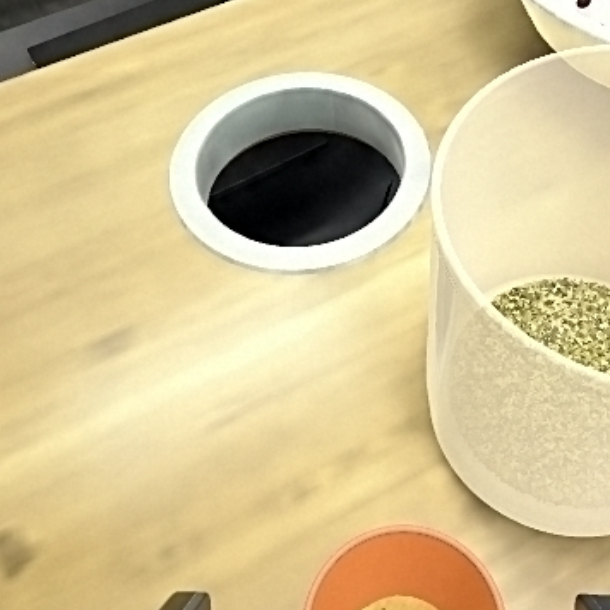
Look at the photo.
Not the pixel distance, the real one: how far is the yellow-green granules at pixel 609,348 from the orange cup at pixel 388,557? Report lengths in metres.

roughly 0.095 metres

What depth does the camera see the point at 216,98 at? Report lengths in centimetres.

It's about 31.7 centimetres away.

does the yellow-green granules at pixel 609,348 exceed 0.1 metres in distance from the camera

Yes

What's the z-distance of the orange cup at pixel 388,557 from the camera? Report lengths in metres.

Looks like 0.180 metres.

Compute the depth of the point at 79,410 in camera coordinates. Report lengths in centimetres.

Its depth is about 25.0 centimetres.

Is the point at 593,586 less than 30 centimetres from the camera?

Yes

